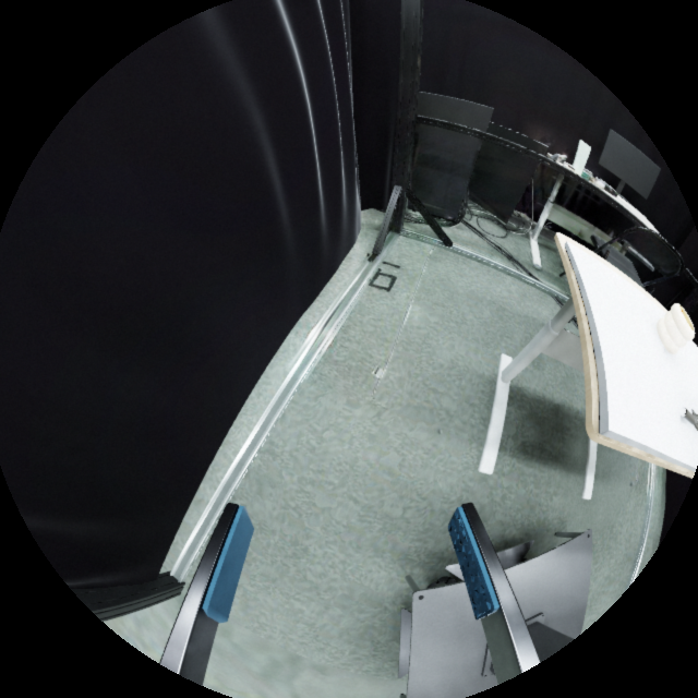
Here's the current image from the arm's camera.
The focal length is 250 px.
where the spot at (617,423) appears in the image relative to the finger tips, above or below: Above.
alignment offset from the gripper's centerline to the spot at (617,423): Right: 387 mm, down: 61 mm.
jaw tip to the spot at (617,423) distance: 403 mm.
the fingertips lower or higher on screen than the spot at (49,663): Higher.
